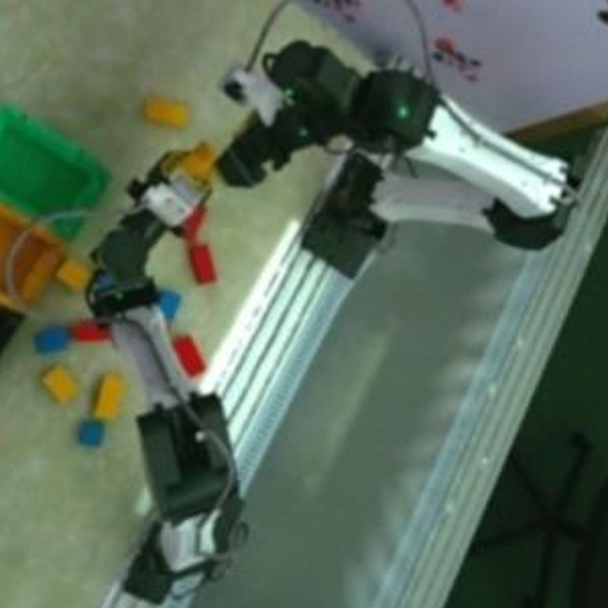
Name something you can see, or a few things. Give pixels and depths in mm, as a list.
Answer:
- green container (72,173): 934 mm

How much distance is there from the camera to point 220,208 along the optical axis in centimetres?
103.4

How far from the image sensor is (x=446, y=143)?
2.209 ft

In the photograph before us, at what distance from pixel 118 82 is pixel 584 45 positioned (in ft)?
2.34

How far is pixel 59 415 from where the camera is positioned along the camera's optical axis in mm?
945

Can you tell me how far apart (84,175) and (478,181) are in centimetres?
58.3

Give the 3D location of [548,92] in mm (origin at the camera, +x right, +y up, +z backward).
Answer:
(414, 363, -1085)

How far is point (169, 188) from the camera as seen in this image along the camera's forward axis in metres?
0.76

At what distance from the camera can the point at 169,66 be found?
3.248 ft

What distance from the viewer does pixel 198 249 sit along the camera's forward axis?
3.271 feet

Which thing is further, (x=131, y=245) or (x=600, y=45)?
(x=600, y=45)

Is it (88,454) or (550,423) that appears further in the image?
(550,423)

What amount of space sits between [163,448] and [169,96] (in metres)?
0.60

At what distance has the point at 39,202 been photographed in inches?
36.06

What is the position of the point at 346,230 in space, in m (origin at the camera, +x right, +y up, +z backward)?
(0.072, 0.130, -1.101)

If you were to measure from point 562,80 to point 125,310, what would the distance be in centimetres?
79.2

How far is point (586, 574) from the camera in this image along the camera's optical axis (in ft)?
5.93

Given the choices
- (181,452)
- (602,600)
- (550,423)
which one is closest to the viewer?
(181,452)
